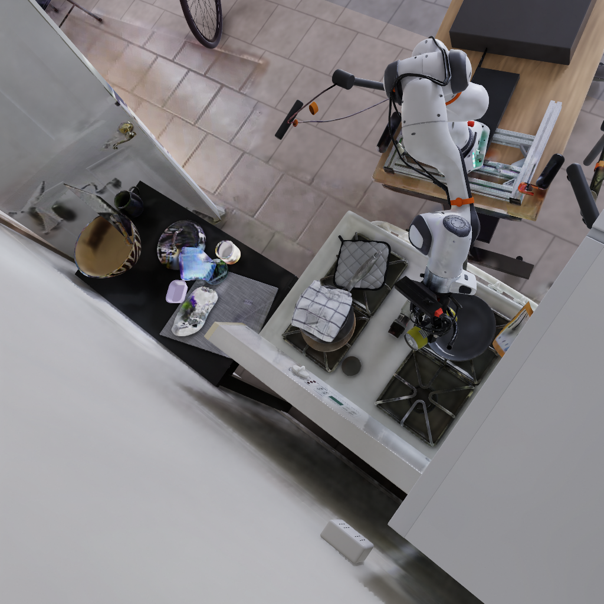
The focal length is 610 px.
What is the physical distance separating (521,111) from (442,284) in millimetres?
1035

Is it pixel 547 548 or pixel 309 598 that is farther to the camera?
pixel 547 548

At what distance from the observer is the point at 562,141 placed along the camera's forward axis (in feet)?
6.886

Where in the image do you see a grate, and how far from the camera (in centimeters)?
(456, 371), 180.4 centimeters

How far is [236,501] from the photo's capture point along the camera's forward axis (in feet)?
3.663

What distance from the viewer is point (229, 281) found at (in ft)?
7.760

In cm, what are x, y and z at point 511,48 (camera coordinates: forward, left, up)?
(222.3, -75.8, 91.8)

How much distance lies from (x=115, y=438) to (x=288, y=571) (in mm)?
349

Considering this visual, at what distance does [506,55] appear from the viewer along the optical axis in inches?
89.37

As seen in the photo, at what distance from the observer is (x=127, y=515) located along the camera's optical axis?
761 mm

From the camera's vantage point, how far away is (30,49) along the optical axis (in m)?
2.165

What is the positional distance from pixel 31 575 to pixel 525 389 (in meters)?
0.895

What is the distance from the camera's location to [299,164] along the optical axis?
3.333 meters

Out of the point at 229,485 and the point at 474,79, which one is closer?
the point at 229,485

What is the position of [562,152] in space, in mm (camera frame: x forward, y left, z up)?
(2094, -889, 510)

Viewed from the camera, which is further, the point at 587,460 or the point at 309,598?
the point at 587,460

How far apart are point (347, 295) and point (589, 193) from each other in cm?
71.4

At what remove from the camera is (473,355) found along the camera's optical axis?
1.747m

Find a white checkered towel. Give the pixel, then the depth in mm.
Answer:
[333, 308], 1817 mm
